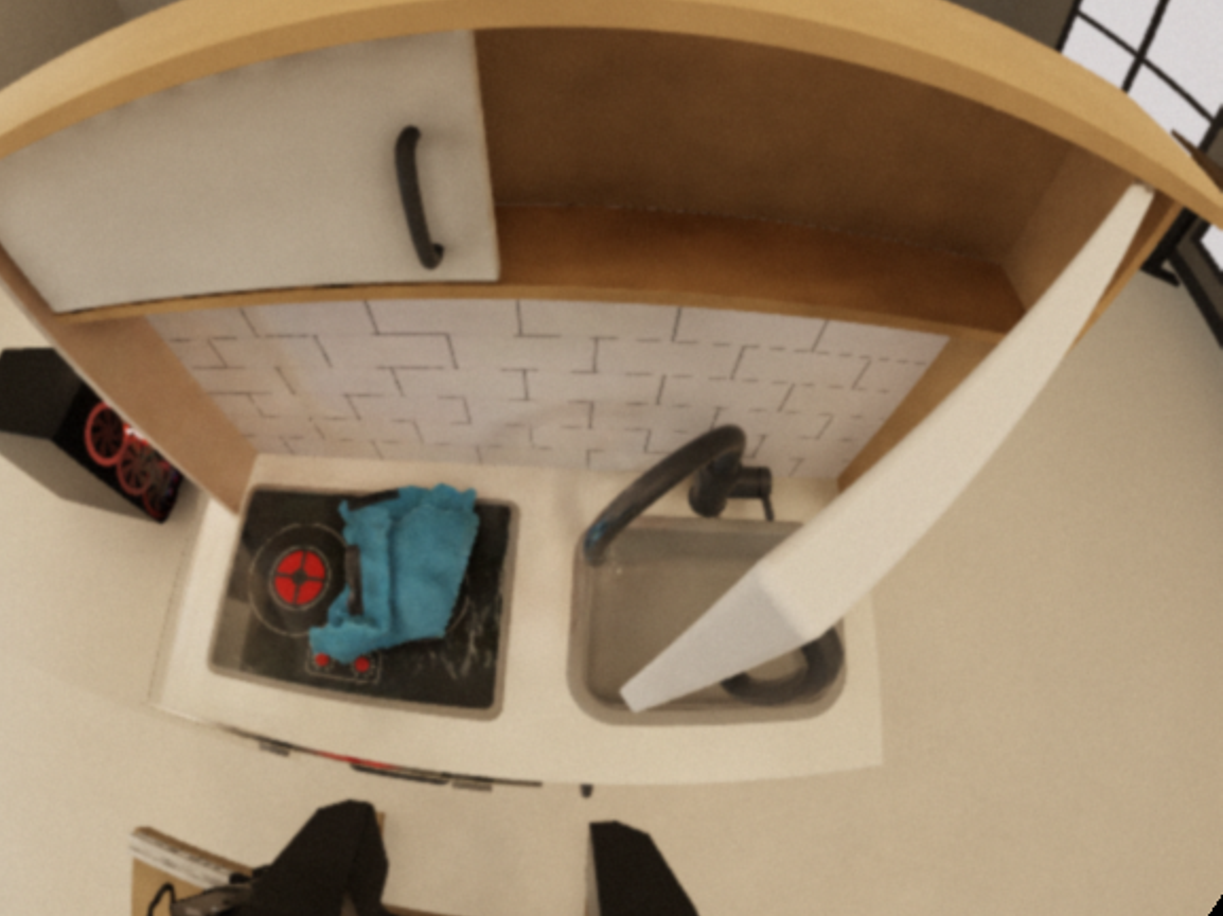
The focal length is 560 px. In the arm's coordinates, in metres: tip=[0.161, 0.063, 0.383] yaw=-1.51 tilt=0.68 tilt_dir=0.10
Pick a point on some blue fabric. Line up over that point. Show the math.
Blue fabric: pixel (412, 550)
Going straight down, the gripper lands at: (541, 765)
Offset right in the picture ≈ -0.106 m
Offset up in the picture ≈ 0.169 m
Picture right, in the arm's axes = (cos(yaw), sin(yaw)) = (cos(-1.51), sin(-1.51)) = (0.061, -0.998)
Picture up, in the arm's axes = (-sin(yaw), cos(yaw)) = (0.998, 0.061)
Move = offset right * picture right + offset up * picture up = -0.106 * (0.061, -0.998) + 0.169 * (0.998, 0.061) = (0.162, 0.116) m
Goal = tip + move = (0.161, 0.063) + (0.162, 0.116) = (0.323, 0.179) m
Distance to move = sqrt(0.162^2 + 0.116^2) = 0.199 m
Already lined up (within 0.02 m)? 0.199 >= 0.02, so no
